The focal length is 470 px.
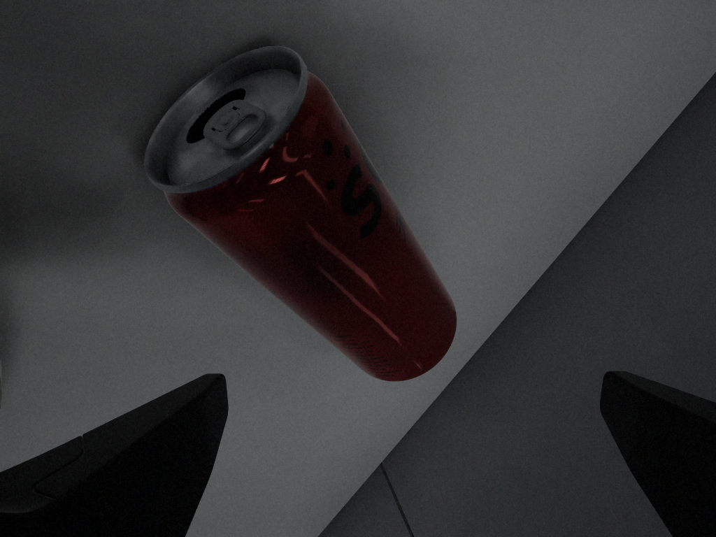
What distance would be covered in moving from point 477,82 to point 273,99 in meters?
0.100

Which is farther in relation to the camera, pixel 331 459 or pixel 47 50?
pixel 331 459

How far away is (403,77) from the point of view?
0.581 ft

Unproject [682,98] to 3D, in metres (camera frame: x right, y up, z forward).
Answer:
(0.171, 0.090, 0.248)

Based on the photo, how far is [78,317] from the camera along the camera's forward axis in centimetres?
19.2

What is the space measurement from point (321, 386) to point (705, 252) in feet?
0.745

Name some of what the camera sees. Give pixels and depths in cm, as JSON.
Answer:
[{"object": "red drink can", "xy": [268, 154], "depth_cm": 11.5}]

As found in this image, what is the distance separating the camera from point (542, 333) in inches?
12.37

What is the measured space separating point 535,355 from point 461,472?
11.0cm

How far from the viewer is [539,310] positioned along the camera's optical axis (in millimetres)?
318

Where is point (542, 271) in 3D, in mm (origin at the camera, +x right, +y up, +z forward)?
(122, -2, 310)

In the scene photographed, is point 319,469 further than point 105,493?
Yes

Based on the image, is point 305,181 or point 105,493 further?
point 305,181

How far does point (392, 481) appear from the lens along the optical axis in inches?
16.21

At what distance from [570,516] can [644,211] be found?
0.188m

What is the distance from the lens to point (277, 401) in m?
0.289

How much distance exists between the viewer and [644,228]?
0.890 feet

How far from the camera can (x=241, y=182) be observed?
117mm
